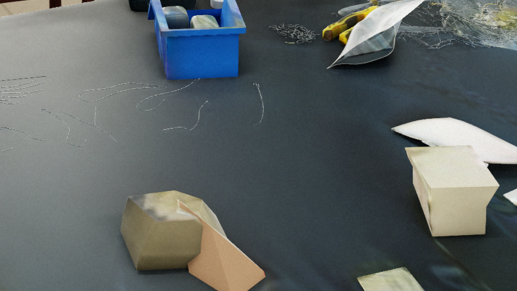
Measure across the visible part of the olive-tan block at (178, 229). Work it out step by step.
Physical span ≈ 12.2 cm
Endpoints: (122, 236), (219, 224)
Span in pixels = √((219 − 122)² + (236 − 224)²) = 98 px
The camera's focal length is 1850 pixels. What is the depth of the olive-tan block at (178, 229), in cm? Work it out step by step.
Distance from the camera = focal length × physical span / span in pixels = 1850 × 12.2 / 98 = 230.3 cm
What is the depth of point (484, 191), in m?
2.31
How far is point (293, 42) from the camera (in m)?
2.88
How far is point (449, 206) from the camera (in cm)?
231.1
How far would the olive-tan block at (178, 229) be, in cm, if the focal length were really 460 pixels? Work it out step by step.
Distance from the camera = focal length × physical span / span in pixels = 460 × 12.2 / 98 = 57.3 cm
